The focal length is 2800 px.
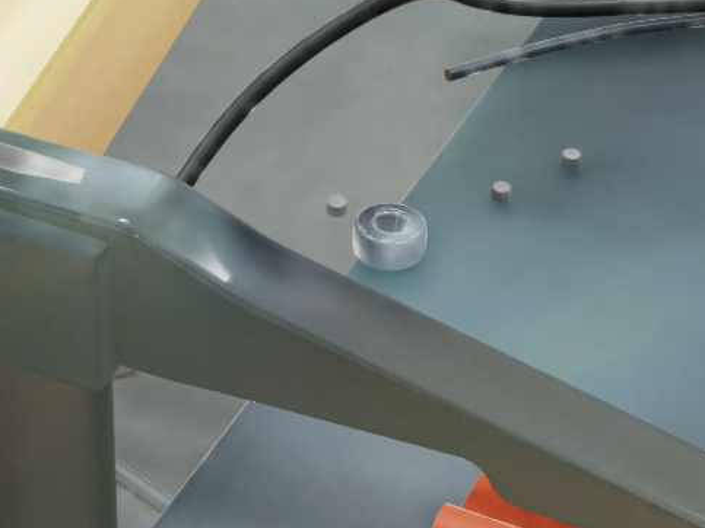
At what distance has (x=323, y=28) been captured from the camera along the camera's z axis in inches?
17.26

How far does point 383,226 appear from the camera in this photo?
379 mm

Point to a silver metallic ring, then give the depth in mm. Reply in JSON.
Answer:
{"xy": [399, 239], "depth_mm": 373}

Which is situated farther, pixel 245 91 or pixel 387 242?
pixel 245 91

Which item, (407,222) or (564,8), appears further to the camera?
(564,8)

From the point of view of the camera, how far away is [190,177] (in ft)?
1.442

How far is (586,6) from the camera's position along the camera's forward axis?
1.388 feet

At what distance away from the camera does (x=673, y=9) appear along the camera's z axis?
0.426 meters

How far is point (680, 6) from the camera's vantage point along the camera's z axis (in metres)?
0.426

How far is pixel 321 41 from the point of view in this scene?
43.8 cm

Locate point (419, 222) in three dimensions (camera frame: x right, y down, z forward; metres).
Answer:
(0.009, -0.006, 0.376)

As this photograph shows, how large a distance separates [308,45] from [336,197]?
0.065 m

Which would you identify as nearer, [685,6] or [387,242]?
[387,242]

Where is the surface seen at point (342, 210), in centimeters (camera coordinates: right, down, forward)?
(-0.1, -0.7, 37.8)

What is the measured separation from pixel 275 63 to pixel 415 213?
7.0 cm

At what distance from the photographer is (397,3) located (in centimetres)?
43.4
